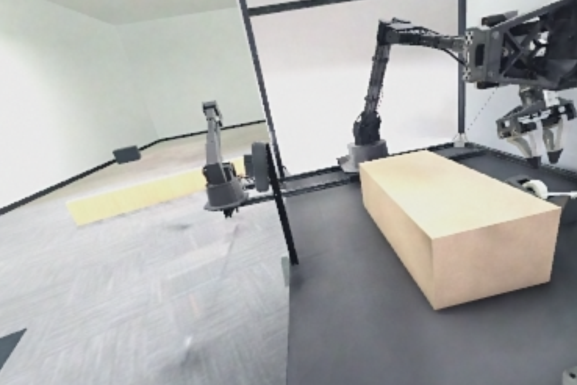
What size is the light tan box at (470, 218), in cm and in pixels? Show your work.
True span ≈ 27.0 cm
Edges: (386, 239), (544, 200)
Span in pixels = √((544 - 386)² + (239 - 200)²) = 163 px
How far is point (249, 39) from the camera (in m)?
0.945
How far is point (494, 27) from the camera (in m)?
0.238
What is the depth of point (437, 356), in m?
0.370
